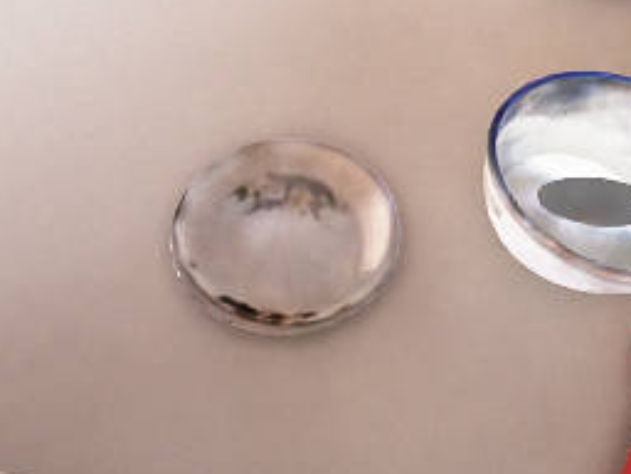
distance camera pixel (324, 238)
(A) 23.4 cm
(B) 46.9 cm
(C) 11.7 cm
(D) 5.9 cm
A

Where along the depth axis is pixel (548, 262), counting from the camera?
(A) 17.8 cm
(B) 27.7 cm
A

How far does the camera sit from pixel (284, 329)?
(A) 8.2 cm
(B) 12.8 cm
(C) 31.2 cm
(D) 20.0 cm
D

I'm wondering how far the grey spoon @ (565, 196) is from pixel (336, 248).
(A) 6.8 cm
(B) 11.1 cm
B

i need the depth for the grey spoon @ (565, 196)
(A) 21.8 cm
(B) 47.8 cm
A

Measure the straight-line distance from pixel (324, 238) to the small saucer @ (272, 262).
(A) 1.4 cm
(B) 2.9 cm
B

